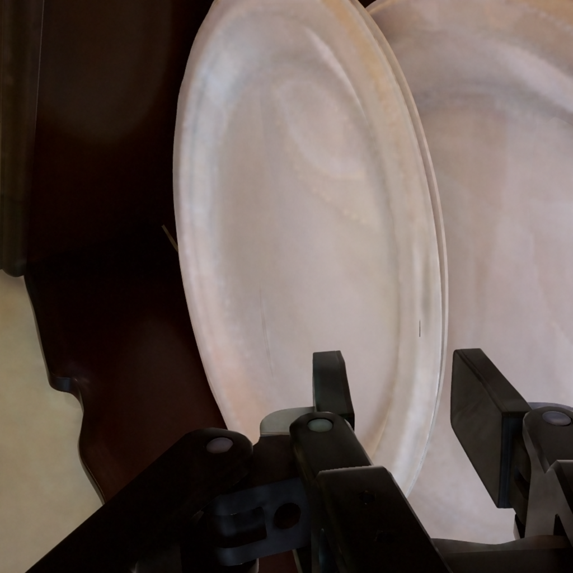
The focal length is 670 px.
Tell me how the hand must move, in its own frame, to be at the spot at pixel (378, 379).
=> 0.4 inches right / 1.5 inches down / 3.5 inches forward
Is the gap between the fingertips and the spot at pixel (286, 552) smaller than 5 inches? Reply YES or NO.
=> NO
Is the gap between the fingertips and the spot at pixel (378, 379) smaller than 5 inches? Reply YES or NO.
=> YES
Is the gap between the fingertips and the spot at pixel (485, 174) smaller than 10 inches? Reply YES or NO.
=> YES
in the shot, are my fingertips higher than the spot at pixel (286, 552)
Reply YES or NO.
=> YES
